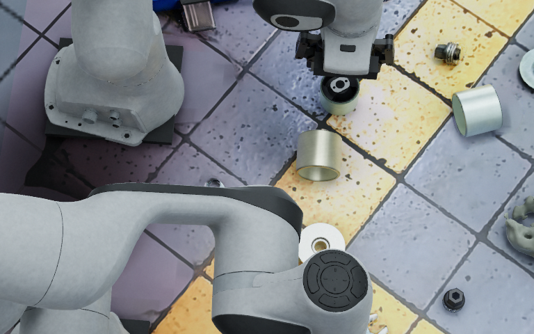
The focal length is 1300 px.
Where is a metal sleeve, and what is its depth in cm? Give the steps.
Location: (314, 167)
Endpoints: (296, 154), (341, 156)
Apparent size = sqrt((341 - 296)^2 + (156 - 154)^2) = 45 px
Actual size ≈ 6.9 cm
Depth = focal length * actual size / apparent size = 1300 * 6.9 / 45 = 199.3 cm
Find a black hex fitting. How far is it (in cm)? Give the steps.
Location: (450, 307)
Endpoints: (445, 294), (462, 307)
Apparent size = sqrt((462 - 445)^2 + (307 - 294)^2) = 21 px
Actual size ≈ 3.3 cm
Depth = focal length * actual size / apparent size = 1300 * 3.3 / 21 = 204.3 cm
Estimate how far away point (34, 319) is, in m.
1.570
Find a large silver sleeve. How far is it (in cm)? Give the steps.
Location: (476, 110)
Endpoints: (471, 88), (482, 132)
Apparent size = sqrt((482 - 471)^2 + (132 - 88)^2) = 45 px
Actual size ≈ 7.1 cm
Depth = focal length * actual size / apparent size = 1300 * 7.1 / 45 = 205.1 cm
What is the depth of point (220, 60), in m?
2.118
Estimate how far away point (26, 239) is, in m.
1.270
